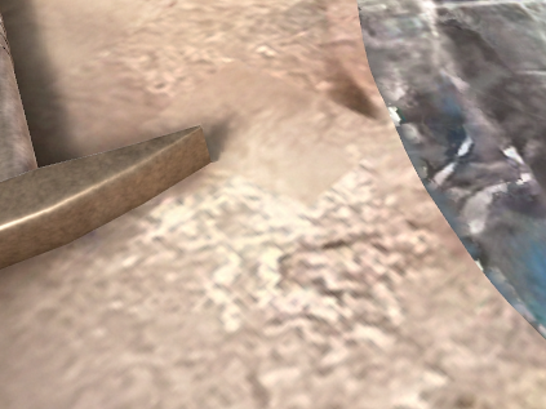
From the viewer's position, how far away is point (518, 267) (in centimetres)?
17.9

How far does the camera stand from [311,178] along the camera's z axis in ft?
0.839

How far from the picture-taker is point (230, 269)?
9.21 inches

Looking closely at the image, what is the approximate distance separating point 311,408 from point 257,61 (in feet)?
0.539

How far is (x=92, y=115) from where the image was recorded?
0.287 metres

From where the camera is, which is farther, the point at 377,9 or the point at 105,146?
the point at 105,146

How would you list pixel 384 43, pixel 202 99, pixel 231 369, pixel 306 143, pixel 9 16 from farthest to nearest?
1. pixel 9 16
2. pixel 202 99
3. pixel 306 143
4. pixel 384 43
5. pixel 231 369

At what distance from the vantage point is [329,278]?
0.228 metres

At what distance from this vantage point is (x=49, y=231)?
0.234 meters

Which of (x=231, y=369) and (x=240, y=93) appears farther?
(x=240, y=93)

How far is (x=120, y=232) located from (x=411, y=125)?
0.379 ft

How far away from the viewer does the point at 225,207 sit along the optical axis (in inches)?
9.88

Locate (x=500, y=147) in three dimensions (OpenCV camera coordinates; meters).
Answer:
(0.073, -0.018, 0.207)

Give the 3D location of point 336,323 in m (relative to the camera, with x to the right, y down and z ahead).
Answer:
(0.021, 0.040, 0.218)

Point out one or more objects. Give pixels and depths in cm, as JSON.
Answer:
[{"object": "hammer", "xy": [21, 195], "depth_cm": 23.1}]

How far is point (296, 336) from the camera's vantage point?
0.216 metres

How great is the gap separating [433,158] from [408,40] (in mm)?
61

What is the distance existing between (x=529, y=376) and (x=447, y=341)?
0.027 m
